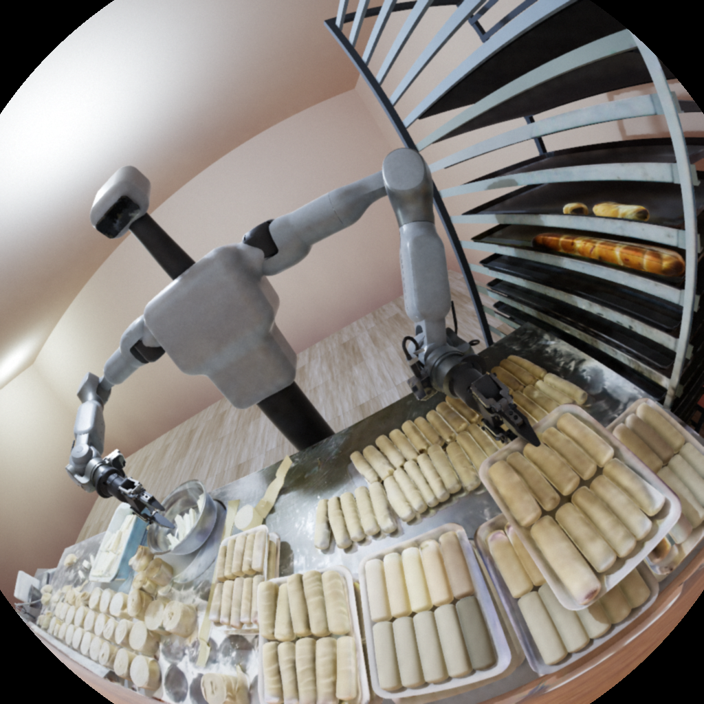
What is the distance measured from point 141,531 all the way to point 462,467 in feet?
3.170

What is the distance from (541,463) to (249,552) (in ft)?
1.533

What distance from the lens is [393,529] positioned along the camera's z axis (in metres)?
0.386

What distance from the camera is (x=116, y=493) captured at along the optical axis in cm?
41.4

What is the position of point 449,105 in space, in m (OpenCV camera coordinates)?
(0.245, -0.621, 0.525)

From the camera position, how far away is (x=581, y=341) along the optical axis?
0.549 metres

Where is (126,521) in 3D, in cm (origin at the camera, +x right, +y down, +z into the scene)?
(-81.3, 61.2, 70.9)

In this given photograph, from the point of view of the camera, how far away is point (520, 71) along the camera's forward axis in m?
0.338

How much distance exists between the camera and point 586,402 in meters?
0.378

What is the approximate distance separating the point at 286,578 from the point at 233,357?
501 millimetres

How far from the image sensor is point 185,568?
0.481 meters

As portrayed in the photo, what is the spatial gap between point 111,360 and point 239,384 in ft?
1.413

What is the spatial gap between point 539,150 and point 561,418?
0.956 meters

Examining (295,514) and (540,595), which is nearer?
(540,595)

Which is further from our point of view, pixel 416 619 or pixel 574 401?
pixel 574 401

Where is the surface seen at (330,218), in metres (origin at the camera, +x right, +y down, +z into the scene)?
(-0.043, -0.267, 0.546)

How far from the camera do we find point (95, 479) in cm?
42.6

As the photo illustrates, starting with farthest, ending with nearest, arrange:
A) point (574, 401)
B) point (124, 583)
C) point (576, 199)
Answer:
1. point (124, 583)
2. point (576, 199)
3. point (574, 401)

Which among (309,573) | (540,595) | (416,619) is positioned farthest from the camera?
(309,573)

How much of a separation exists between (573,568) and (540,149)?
1.111m

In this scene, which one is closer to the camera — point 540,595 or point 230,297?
point 540,595

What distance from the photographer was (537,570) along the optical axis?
18.6cm

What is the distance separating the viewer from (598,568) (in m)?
0.128
